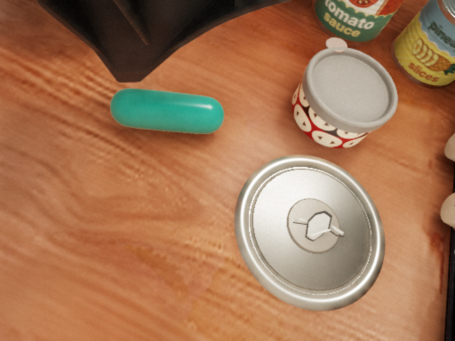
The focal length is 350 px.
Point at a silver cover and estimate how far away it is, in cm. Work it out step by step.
Position in the image: (323, 218)
Edge pixels: (251, 174), (367, 291)
Span in the image = √((367 - 251)² + (291 - 174)²) = 165 px
Real span ≈ 10.1 cm
Distance = focal length × real span / span in the image = 350 × 10.1 / 165 = 21.4 cm
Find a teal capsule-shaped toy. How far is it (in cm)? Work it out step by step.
Position in the image: (175, 112)
Edge pixels: (110, 105), (223, 117)
Span in the image = √((223 - 110)² + (117 - 105)²) = 114 px
Real span ≈ 7.0 cm
Distance = focal length × real span / span in the image = 350 × 7.0 / 114 = 21.5 cm
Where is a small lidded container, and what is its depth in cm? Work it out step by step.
Position in the image: (307, 121)
Edge pixels: (292, 99), (354, 145)
Span in the image = √((354 - 292)² + (145 - 99)²) = 77 px
Real span ≈ 5.6 cm
Distance = focal length × real span / span in the image = 350 × 5.6 / 77 = 25.5 cm
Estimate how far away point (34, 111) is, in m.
0.223
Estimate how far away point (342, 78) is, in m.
0.243
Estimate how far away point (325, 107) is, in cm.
22.4
